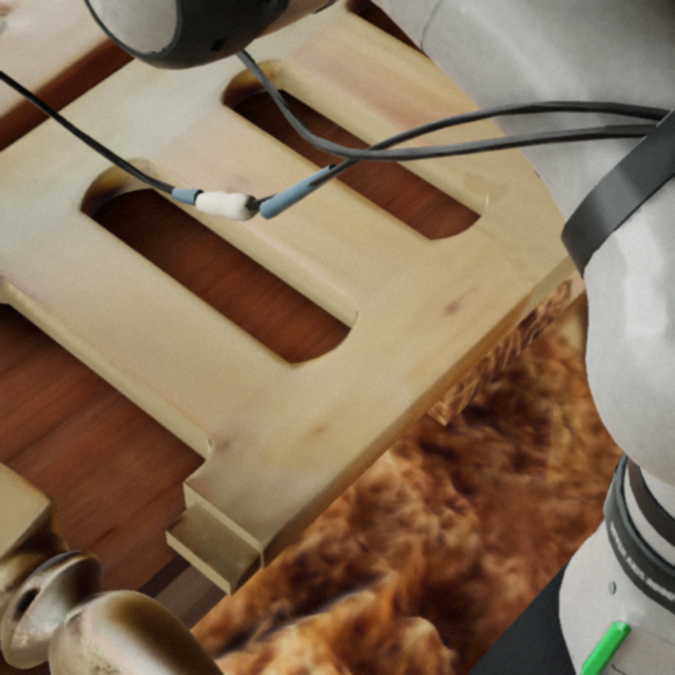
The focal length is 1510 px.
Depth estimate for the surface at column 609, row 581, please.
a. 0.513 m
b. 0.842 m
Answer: b. 0.842 m
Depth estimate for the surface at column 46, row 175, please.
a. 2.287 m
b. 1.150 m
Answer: b. 1.150 m
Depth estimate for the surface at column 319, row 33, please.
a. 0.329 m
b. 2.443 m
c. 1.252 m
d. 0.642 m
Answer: c. 1.252 m
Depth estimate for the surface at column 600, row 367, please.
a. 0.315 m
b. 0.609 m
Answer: b. 0.609 m
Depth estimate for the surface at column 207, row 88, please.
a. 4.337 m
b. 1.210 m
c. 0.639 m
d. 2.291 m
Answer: b. 1.210 m
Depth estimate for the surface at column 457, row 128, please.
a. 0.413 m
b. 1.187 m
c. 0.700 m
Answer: b. 1.187 m
